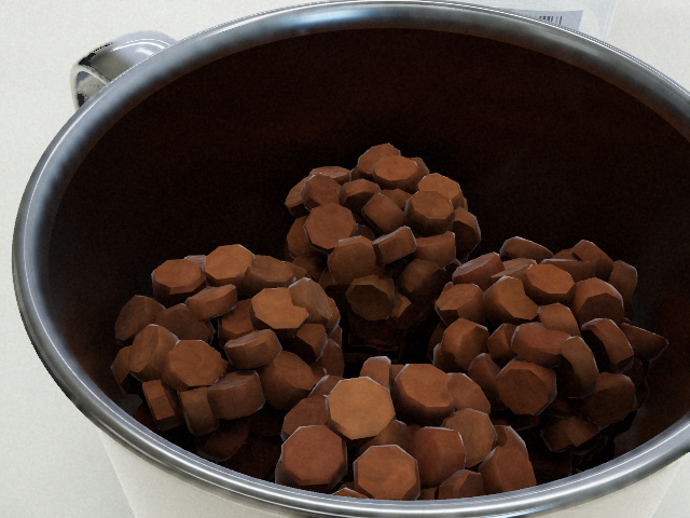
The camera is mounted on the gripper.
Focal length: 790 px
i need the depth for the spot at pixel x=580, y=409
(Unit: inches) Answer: 4.0 inches
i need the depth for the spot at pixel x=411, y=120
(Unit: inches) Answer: 5.1 inches
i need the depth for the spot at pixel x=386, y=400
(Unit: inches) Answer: 3.6 inches
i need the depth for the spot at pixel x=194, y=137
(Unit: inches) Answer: 4.6 inches
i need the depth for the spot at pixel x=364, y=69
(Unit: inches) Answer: 4.9 inches
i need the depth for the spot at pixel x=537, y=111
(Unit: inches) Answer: 4.7 inches
